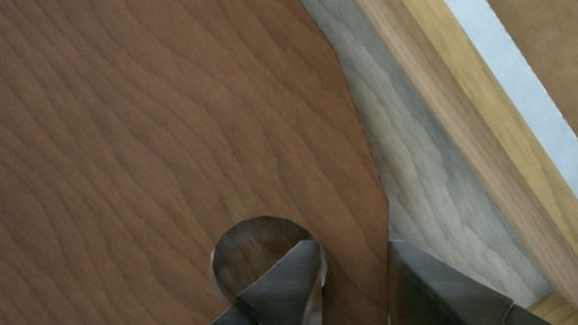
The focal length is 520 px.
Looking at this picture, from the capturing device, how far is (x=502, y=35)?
0.077 metres

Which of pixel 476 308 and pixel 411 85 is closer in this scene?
pixel 476 308

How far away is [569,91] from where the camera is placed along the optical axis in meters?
0.115

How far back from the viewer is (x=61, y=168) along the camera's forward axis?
10.3 centimetres

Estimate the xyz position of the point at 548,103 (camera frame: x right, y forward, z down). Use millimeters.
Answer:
(39, 78, -9)

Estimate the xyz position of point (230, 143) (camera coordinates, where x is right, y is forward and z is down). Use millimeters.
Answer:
(-11, 101, -4)

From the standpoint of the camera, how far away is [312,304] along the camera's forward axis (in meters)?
0.081

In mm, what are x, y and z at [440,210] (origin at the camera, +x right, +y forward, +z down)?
(35, 121, 11)

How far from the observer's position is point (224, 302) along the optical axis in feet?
0.358

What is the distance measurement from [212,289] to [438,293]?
4.9cm

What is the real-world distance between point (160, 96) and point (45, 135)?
0.080ft

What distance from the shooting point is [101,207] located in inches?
4.10

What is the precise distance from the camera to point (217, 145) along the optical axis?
101 millimetres

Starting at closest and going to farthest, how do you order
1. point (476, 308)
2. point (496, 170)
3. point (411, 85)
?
1. point (476, 308)
2. point (496, 170)
3. point (411, 85)

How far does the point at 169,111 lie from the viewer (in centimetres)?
10.0

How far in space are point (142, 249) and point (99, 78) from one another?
0.114 feet

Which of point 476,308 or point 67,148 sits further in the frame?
point 67,148

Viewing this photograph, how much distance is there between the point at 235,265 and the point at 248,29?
57mm

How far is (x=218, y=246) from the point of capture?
0.407 ft

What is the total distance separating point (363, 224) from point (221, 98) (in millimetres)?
37

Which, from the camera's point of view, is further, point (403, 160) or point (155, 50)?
point (403, 160)

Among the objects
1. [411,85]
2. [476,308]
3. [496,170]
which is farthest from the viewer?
[411,85]

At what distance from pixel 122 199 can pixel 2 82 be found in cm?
3.2
